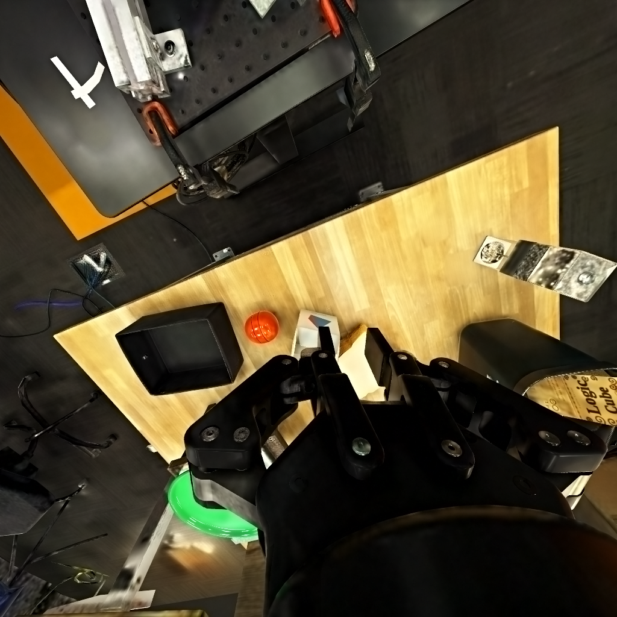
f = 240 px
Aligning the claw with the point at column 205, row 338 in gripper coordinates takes 22.2 cm to the left and 13.4 cm down.
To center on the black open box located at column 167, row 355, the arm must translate left.
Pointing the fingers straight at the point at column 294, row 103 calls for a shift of 4.4 cm to the left and 22.6 cm up.
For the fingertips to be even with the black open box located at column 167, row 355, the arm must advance 27.3 cm.
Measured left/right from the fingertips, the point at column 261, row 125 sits 9.0 cm to the left.
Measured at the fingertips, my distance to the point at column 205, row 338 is 37.3 cm.
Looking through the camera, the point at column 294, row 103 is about 32.7 cm away.
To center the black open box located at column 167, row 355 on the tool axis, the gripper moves 30.4 cm to the left and 17.3 cm down.
